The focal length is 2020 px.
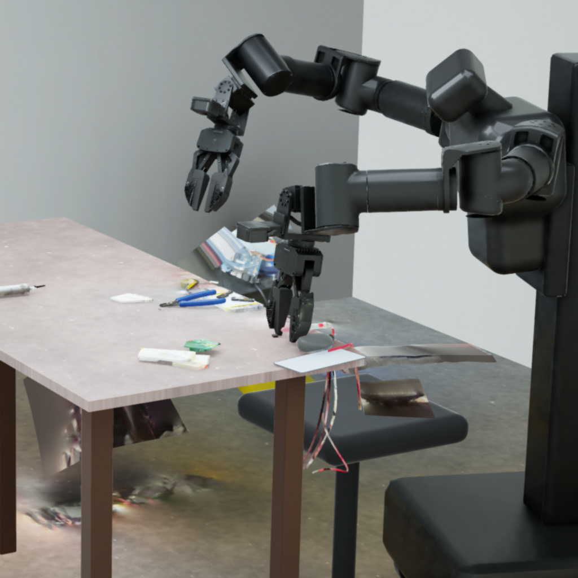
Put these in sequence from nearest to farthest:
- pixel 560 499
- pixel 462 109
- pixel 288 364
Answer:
pixel 288 364 < pixel 462 109 < pixel 560 499

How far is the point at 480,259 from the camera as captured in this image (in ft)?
13.422

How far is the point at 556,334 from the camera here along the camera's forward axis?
4.104 m

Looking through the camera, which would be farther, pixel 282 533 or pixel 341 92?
pixel 341 92

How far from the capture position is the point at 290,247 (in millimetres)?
3599

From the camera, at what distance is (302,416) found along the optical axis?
3.543 meters

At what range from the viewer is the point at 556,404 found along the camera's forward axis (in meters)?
4.137

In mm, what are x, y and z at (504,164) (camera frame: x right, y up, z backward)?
(380, 219, -3560)

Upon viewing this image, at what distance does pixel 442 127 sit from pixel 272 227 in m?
0.804

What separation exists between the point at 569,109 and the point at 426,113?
0.384m

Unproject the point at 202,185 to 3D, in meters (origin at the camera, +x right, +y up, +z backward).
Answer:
(-0.181, 0.216, -4.246)

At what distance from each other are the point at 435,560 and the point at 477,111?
90.7 centimetres

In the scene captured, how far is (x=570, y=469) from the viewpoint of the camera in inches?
164.55

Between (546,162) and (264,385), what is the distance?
1.155 meters

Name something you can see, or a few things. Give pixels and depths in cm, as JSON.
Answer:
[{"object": "blue handled pliers", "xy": [185, 302], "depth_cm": 383.9}, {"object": "dark bent sheet", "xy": [458, 353], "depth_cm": 384.1}]

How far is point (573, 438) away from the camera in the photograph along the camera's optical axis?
4163 mm

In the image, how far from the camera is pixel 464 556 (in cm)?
402.2

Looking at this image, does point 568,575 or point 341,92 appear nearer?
point 568,575
